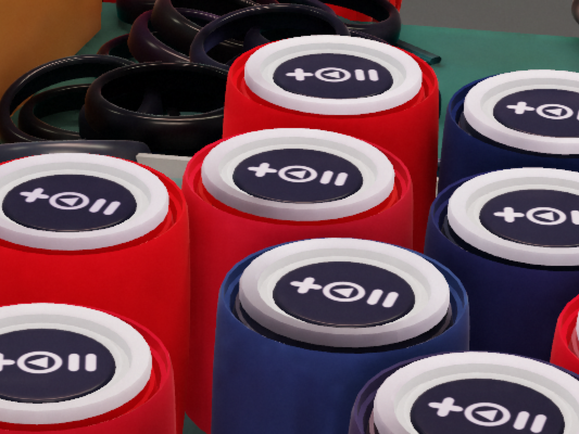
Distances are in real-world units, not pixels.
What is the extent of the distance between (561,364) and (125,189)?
7.18 inches

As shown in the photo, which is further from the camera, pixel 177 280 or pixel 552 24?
pixel 552 24

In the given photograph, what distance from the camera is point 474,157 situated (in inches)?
39.51

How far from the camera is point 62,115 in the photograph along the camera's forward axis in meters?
1.325

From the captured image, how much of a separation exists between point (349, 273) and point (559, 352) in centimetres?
8.1

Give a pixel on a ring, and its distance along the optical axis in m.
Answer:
(326, 21), 1.310 m

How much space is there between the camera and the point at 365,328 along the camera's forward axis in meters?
0.860

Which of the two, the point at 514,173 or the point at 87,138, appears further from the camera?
the point at 87,138

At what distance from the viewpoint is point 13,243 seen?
3.002ft

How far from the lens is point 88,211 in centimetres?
93.5

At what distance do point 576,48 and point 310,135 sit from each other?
48.6cm

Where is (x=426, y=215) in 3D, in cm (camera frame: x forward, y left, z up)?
(105.7, -5.5, 0.1)

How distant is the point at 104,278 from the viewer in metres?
0.911

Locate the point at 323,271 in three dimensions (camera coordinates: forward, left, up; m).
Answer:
(0.900, -0.011, -0.019)

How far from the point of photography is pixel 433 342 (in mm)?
862

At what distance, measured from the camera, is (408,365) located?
83.8 centimetres

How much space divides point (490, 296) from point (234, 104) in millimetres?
169
